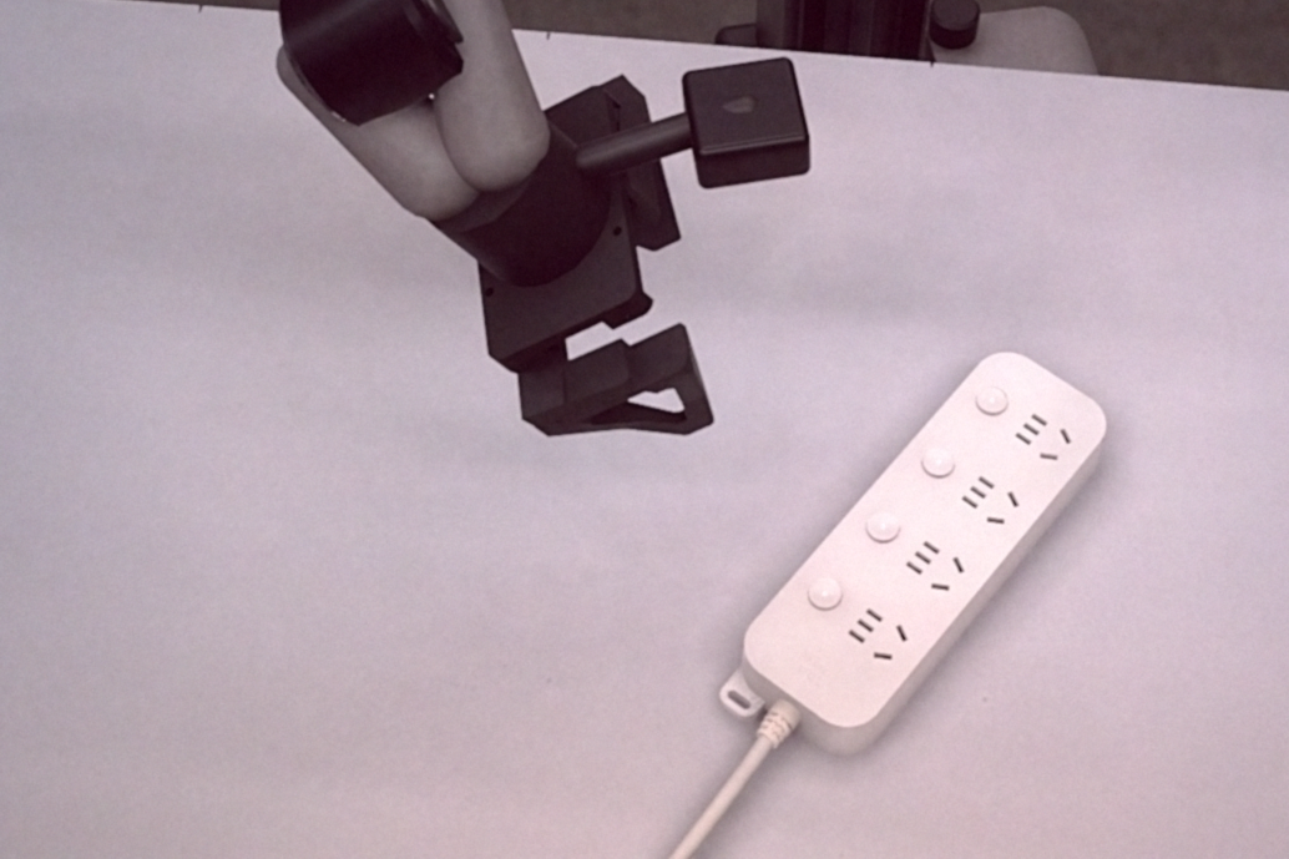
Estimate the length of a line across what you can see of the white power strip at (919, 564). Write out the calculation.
Physical span: about 7.2 cm
Edges: (852, 508), (978, 612)
Span in the image = sqrt((978 - 852)^2 + (612 - 508)^2) = 163 px
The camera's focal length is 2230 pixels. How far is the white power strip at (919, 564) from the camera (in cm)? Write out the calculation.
Distance = focal length * physical span / span in the image = 2230 * 7.2 / 163 = 98.5 cm
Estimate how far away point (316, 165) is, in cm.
111.5
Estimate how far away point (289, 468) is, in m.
1.02
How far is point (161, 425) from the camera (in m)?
1.03
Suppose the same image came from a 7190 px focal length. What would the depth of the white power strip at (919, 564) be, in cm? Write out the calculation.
Distance = focal length * physical span / span in the image = 7190 * 7.2 / 163 = 317.6 cm
